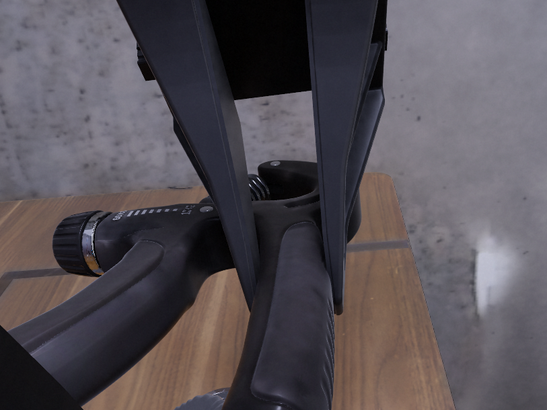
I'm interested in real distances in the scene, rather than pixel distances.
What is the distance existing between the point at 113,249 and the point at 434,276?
34.43 inches

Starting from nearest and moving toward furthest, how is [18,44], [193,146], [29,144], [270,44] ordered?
[193,146], [270,44], [18,44], [29,144]

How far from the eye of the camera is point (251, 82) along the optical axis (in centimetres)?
20.7

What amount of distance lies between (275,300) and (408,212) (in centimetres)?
85.1

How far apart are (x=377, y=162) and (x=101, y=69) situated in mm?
413

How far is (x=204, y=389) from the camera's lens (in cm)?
54.6

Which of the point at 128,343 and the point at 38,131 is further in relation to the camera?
the point at 38,131

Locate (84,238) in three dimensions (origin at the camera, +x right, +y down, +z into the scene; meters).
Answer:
(-0.061, 0.011, 0.208)

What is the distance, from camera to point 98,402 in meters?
0.549

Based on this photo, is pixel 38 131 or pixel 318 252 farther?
pixel 38 131

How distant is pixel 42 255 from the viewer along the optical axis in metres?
0.813

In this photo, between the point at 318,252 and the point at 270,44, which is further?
the point at 270,44

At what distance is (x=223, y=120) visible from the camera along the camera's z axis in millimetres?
154

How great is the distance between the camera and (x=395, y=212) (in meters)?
0.810

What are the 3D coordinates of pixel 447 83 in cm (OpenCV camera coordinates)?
(24.4, -17.1, 87.6)

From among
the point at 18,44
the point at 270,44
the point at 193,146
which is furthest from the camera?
the point at 18,44

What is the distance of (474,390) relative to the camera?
3.649 feet

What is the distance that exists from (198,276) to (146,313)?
0.031 meters

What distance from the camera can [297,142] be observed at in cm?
92.8

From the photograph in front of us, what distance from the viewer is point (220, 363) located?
576mm

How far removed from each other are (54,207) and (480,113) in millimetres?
637

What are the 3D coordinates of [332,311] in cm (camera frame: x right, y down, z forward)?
(1.5, 2.6, 15.1)

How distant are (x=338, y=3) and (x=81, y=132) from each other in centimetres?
85.5
